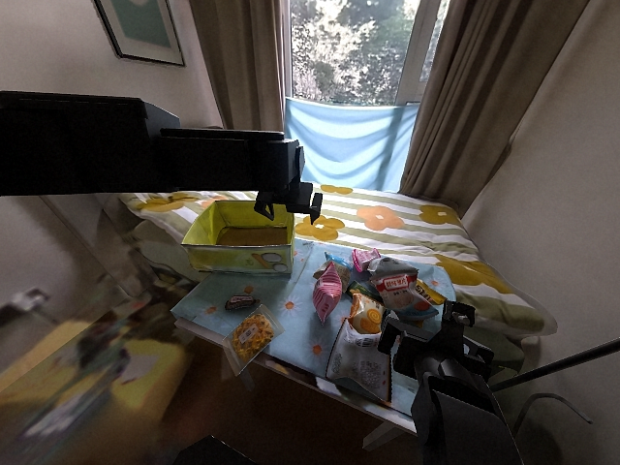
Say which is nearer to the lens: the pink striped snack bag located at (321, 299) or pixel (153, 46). pink striped snack bag located at (321, 299)
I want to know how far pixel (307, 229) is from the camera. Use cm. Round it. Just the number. 112
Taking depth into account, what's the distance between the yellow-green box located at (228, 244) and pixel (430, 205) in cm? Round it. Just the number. 136
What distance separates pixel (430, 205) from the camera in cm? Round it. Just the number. 133
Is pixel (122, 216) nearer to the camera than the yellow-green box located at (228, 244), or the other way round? yellow-green box located at (228, 244)
